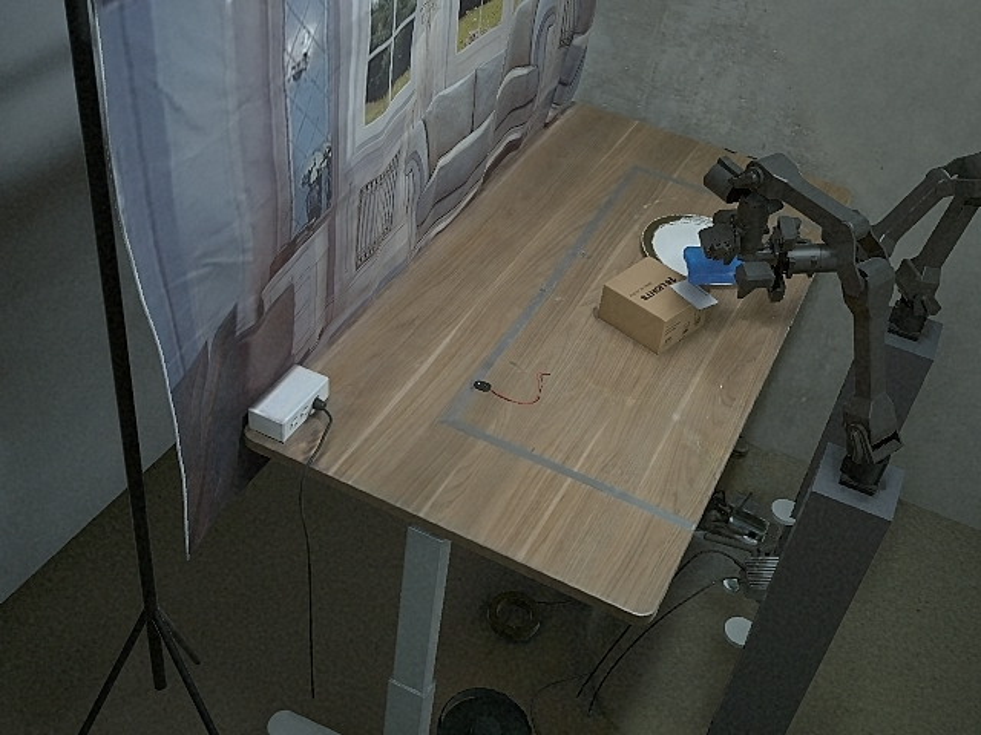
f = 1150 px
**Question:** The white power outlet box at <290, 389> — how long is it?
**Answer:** About 0.15 m

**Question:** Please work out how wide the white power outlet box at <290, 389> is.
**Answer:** About 0.08 m

